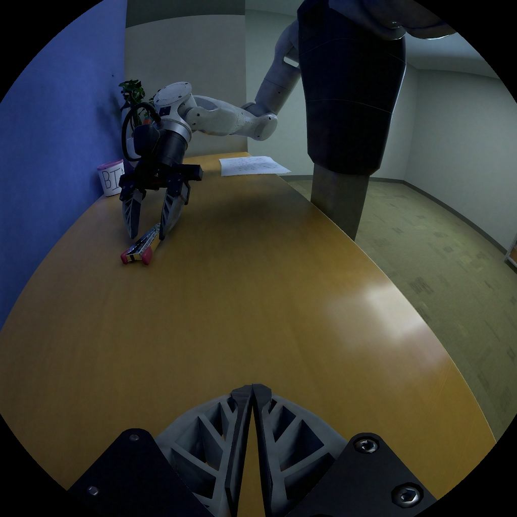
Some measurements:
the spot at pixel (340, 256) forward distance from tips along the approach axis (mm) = 166
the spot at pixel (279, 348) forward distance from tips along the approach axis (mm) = 76
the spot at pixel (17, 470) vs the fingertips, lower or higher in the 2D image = lower
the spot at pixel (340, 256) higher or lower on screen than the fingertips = higher
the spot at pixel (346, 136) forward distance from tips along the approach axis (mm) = 177
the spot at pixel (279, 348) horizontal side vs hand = right
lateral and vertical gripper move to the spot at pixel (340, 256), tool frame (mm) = right: 111, then up: 89
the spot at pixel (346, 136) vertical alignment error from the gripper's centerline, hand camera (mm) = up: 301
